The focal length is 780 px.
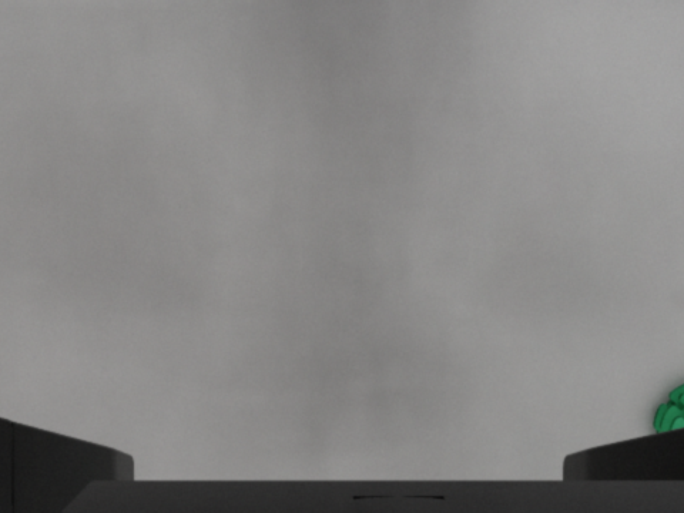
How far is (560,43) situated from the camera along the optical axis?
25.2 centimetres

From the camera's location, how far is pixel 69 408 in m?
0.269

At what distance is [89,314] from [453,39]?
0.495 ft

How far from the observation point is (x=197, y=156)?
0.838 ft

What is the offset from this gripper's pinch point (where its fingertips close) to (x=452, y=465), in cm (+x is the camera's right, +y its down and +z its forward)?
(3.7, 2.9, 11.7)

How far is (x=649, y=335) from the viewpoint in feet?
0.883

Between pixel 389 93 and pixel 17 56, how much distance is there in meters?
0.120

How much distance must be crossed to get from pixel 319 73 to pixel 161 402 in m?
0.124

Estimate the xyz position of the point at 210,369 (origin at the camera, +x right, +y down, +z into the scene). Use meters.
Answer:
(-0.045, 0.039, 0.268)

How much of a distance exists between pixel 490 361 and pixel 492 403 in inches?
0.60

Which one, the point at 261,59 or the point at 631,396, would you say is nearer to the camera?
the point at 261,59

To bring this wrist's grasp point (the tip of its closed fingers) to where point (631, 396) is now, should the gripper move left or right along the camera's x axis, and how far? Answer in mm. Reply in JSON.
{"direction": "right", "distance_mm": 98}

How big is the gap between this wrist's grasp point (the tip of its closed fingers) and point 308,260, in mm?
113

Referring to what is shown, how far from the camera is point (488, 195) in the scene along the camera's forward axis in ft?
0.853

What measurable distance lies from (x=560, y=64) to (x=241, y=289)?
127mm

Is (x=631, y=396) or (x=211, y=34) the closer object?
(x=211, y=34)

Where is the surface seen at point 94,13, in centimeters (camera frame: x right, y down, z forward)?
(-7.9, -7.7, 24.7)

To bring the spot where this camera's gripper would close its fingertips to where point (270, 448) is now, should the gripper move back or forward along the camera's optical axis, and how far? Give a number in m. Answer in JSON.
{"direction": "forward", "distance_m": 0.115}

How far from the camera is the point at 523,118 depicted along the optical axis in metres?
0.256

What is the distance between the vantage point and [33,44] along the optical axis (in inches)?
9.78

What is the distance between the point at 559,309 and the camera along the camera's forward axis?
0.875 ft

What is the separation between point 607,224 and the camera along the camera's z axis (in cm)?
26.2

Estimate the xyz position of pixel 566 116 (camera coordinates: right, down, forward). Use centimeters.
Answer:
(7.3, -4.5, 25.6)

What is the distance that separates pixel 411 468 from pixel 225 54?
15.4cm
